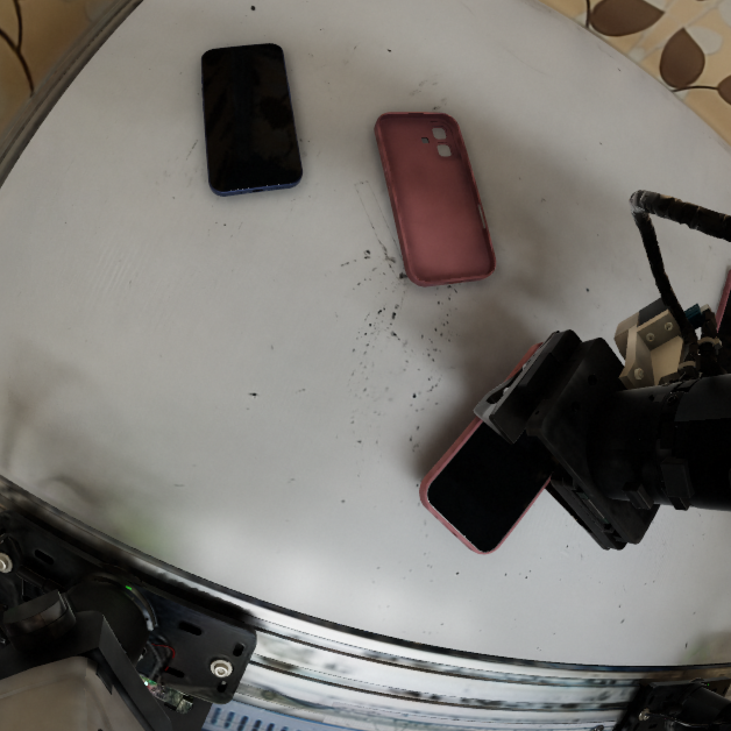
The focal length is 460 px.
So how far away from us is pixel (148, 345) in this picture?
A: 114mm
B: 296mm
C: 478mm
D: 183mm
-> B
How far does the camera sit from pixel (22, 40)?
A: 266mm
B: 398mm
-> A
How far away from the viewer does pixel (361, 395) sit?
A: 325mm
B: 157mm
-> A
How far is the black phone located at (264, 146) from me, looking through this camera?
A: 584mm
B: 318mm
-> B
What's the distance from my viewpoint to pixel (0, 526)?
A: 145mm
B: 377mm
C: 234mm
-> C
